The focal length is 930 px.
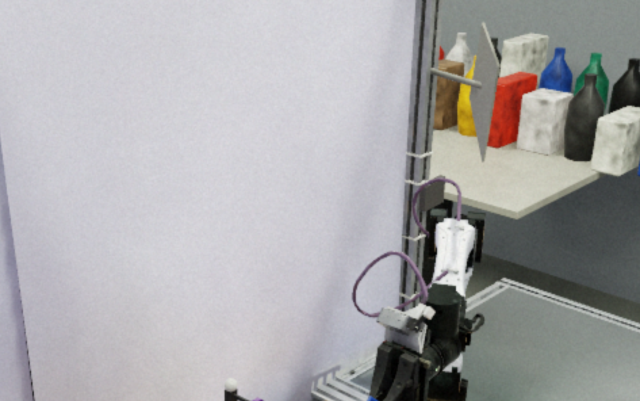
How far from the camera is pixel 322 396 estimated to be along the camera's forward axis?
190.5cm

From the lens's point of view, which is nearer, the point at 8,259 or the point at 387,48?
the point at 8,259

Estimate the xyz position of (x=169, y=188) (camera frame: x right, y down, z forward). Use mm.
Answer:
(-241, -19, 1486)

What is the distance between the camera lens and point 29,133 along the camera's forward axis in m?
1.26

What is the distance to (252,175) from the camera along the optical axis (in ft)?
5.35

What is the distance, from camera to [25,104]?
124.6 centimetres

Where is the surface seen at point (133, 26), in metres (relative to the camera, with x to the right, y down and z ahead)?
(-0.272, -0.252, 1.358)

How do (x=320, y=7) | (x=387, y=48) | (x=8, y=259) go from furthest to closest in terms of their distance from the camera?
(x=387, y=48), (x=320, y=7), (x=8, y=259)

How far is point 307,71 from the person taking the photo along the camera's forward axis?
1.68m

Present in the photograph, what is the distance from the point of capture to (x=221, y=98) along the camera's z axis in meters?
1.53

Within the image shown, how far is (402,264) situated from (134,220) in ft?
2.58

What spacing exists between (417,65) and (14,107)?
918 millimetres

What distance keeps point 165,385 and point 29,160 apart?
1.649ft

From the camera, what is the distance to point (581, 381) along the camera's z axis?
6.536ft

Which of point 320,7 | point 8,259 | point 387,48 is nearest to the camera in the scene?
point 8,259

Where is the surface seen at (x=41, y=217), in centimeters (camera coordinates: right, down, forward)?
(-39.9, 2.3, 130.6)

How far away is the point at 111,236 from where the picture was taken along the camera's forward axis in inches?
55.67

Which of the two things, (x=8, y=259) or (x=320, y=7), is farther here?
(x=320, y=7)

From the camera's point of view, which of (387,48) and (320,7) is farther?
(387,48)

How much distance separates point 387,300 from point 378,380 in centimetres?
76.2

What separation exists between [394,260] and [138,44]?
87.3 centimetres

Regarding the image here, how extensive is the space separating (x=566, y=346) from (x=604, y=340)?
0.10 metres

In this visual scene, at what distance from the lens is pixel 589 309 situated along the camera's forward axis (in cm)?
231.5
